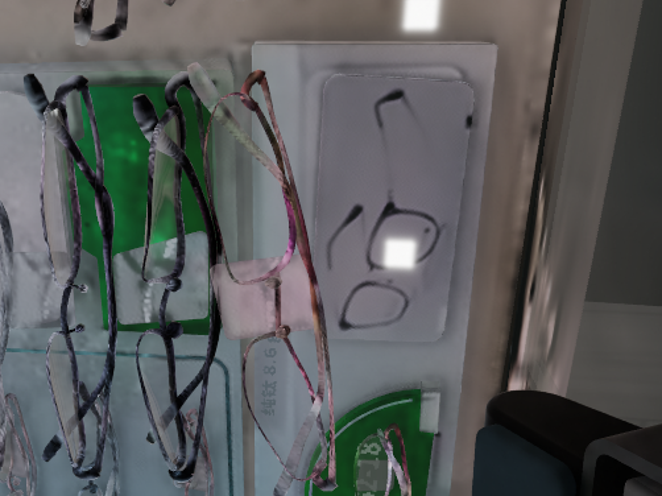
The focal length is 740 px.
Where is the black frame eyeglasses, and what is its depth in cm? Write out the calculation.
Pixel: (150, 290)
Edges: (168, 81), (168, 466)
Span in pixels = 466 - 81 = 385 px
Physical span ~ 11.8 cm
Depth = focal length * physical span / span in pixels = 740 * 11.8 / 385 = 22.7 cm
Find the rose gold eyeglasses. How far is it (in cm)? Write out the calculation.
Pixel: (268, 203)
Edges: (213, 287), (313, 265)
Span in pixels = sqrt((313 - 213)**2 + (287 - 265)**2) = 102 px
Physical span ~ 3.3 cm
Depth = focal length * physical span / span in pixels = 740 * 3.3 / 102 = 23.9 cm
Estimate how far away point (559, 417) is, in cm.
11.5
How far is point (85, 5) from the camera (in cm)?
18.7
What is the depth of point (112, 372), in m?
0.254
